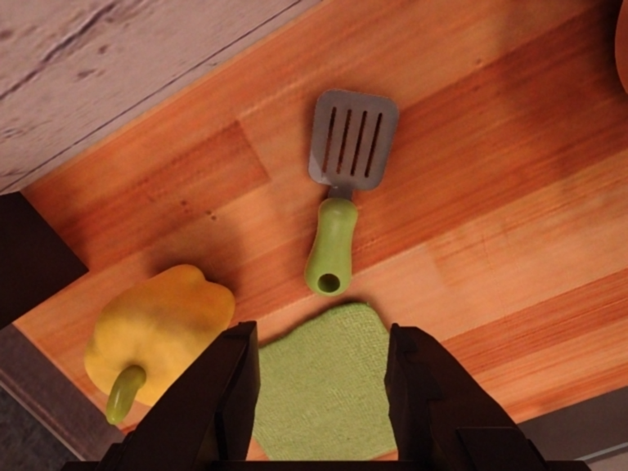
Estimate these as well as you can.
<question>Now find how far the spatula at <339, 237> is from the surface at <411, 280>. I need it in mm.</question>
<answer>51 mm.</answer>
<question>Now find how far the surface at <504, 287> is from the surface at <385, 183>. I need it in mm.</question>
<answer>83 mm.</answer>
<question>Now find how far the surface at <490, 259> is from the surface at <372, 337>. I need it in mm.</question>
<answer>70 mm.</answer>
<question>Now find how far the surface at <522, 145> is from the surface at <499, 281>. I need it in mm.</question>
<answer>66 mm.</answer>
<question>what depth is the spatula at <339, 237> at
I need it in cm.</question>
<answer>13.1 cm.</answer>
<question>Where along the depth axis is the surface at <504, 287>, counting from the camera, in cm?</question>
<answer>15.8 cm.</answer>
